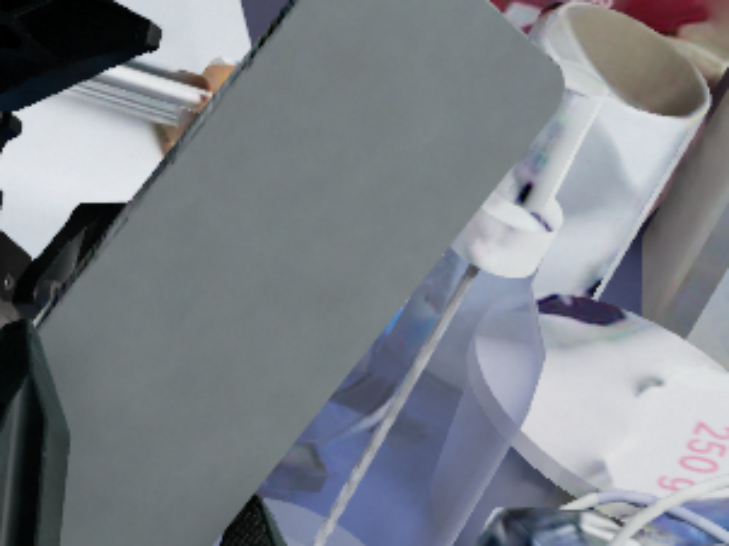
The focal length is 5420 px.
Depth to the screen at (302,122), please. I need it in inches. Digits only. 39.5
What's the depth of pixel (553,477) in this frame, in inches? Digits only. 54.7
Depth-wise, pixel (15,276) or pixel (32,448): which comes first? pixel (32,448)
